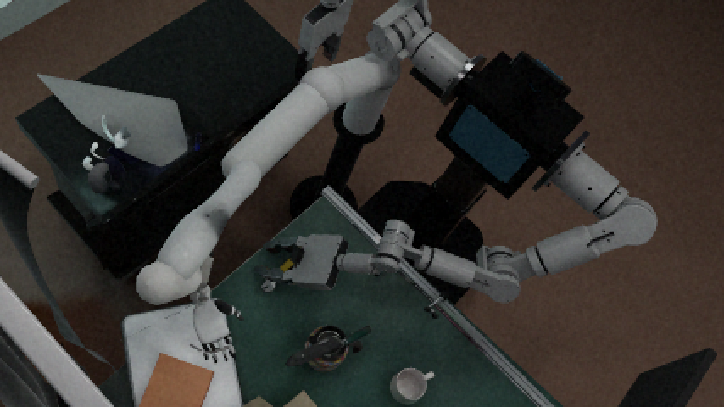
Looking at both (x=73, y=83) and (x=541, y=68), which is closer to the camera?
(x=541, y=68)

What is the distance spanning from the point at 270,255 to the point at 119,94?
0.73m

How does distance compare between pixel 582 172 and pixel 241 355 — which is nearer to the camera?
pixel 582 172

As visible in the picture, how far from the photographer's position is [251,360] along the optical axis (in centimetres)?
206.1

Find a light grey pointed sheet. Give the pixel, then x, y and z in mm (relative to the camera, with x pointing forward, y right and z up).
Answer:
(161, 139), at (2234, -633, 201)

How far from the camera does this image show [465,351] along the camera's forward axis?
2.21 metres

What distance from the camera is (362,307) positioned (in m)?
2.20

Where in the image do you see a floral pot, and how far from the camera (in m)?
[321, 363], 2.013 m

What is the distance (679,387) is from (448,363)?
24.69 inches

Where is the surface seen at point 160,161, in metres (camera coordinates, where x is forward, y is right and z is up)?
(2.216, -0.633, 0.130)

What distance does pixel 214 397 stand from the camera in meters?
1.98

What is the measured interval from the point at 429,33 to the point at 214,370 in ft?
3.68

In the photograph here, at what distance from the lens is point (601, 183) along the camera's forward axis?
75.83 inches

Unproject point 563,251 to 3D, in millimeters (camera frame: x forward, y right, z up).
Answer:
(1919, 520, -124)

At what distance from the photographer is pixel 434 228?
2522mm

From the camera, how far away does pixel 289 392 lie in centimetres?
204.7

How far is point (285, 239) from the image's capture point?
2.14 metres

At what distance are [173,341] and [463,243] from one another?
1318 millimetres

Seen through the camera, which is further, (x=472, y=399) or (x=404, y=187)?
(x=404, y=187)
